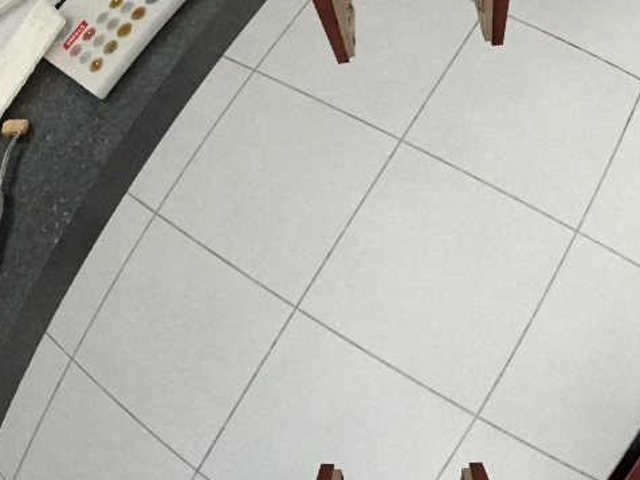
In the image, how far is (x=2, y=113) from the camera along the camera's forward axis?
0.309 metres

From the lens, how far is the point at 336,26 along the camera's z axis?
140 millimetres

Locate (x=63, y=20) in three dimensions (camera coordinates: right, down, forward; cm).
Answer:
(-17.2, -14.0, 30.1)

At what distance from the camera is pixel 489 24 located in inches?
5.43

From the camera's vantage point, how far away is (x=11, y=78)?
1.019ft

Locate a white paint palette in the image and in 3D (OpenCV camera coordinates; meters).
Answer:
(129,15), at (-0.122, -0.137, 0.296)

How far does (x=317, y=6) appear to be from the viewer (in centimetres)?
13.3

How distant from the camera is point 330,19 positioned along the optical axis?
0.138m

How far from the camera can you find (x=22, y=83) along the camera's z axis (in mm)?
307

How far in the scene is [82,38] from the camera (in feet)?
0.993
